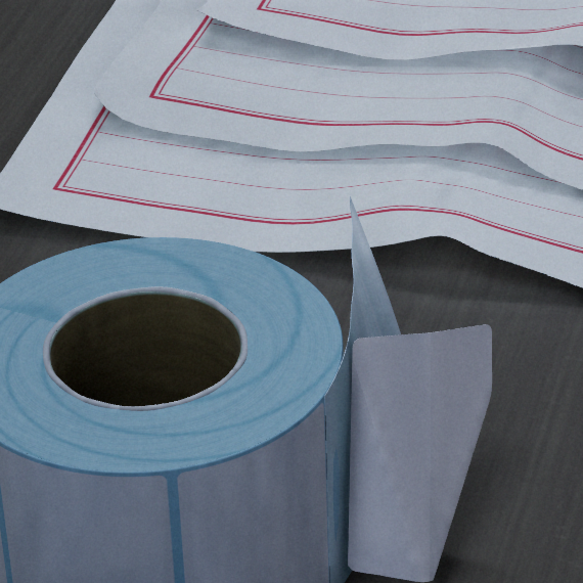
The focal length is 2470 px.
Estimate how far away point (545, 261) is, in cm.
65.8
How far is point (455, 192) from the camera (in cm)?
68.1
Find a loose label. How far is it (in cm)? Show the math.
Location: (444, 411)
Edge pixels: (417, 581), (422, 333)
Size in the image = sqrt((422 - 417)**2 + (581 - 333)**2) = 248 px
Actual size ~ 5.7 cm
Depth = focal length * actual size / size in the image = 2470 * 5.7 / 248 = 56.8 cm
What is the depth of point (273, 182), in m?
0.704
